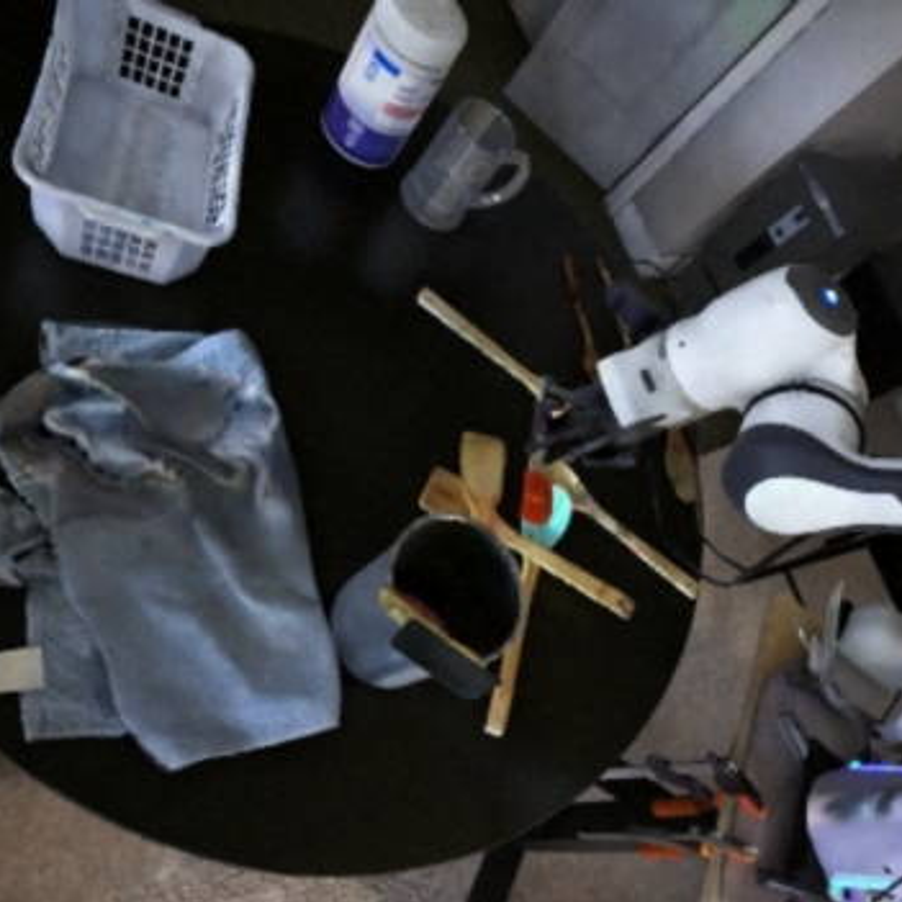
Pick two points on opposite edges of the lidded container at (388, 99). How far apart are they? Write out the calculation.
Actual span ≈ 10.8 cm
Edges: (342, 70), (418, 118)
Span in the image = sqrt((418 - 342)^2 + (118 - 70)^2) = 90 px
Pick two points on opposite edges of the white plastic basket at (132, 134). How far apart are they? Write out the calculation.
Actual span ≈ 28.7 cm
Edges: (101, 266), (176, 10)
Span in the image = sqrt((176 - 101)^2 + (266 - 10)^2) = 267 px
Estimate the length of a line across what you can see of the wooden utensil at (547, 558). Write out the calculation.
Actual span ≈ 20.9 cm
Edges: (491, 521), (631, 613)
Span in the image = sqrt((631 - 491)^2 + (613 - 521)^2) = 168 px
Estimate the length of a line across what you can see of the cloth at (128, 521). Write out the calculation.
Actual span ≈ 44.2 cm
Edges: (85, 321), (182, 767)
Span in the image = sqrt((182 - 85)^2 + (767 - 321)^2) = 456 px
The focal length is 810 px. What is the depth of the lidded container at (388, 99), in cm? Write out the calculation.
Distance from the camera = focal length * actual span / span in the image = 810 * 10.8 / 90 = 97.2 cm
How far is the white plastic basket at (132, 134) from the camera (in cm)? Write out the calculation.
Distance from the camera = focal length * actual span / span in the image = 810 * 28.7 / 267 = 87.1 cm
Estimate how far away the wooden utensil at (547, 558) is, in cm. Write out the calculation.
Distance from the camera = focal length * actual span / span in the image = 810 * 20.9 / 168 = 100.8 cm
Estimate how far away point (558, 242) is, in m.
1.226
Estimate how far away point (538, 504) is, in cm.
84.6
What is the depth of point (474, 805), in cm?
83.4
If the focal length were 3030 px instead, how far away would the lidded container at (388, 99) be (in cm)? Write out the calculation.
Distance from the camera = focal length * actual span / span in the image = 3030 * 10.8 / 90 = 363.6 cm
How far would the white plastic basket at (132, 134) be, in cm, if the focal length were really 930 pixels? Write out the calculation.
Distance from the camera = focal length * actual span / span in the image = 930 * 28.7 / 267 = 100.0 cm
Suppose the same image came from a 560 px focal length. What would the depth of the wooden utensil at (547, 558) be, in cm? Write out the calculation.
Distance from the camera = focal length * actual span / span in the image = 560 * 20.9 / 168 = 69.7 cm
